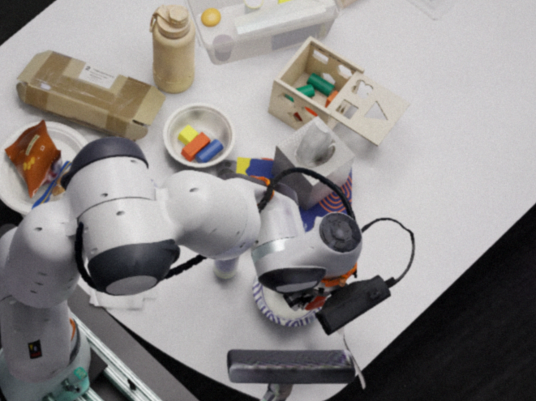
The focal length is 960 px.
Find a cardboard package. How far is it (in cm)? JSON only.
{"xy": [117, 108], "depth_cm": 205.5}
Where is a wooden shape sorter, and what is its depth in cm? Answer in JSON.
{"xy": [358, 125], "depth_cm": 197.0}
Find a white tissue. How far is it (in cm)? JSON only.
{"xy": [318, 138], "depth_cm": 183.4}
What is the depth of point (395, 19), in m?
2.250
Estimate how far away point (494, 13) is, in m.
2.259
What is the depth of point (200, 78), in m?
2.176
